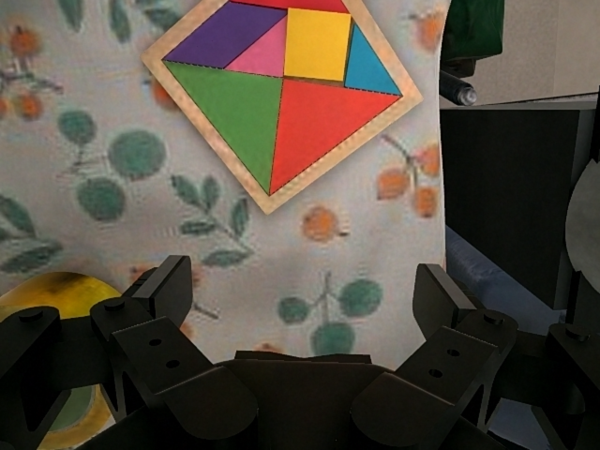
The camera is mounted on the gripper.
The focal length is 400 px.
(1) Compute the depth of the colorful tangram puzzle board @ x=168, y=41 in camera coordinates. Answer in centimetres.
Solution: 22.7 cm
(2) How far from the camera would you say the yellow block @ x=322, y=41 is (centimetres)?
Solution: 22.4 cm
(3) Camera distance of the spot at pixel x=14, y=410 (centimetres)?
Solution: 8.2 cm
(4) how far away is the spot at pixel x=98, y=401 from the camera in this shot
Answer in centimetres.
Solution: 24.6 cm
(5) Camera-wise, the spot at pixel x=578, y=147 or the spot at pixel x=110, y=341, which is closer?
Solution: the spot at pixel x=110, y=341
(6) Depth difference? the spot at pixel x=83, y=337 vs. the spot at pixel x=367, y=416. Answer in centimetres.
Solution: 3.9 cm
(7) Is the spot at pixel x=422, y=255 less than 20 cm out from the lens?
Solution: no
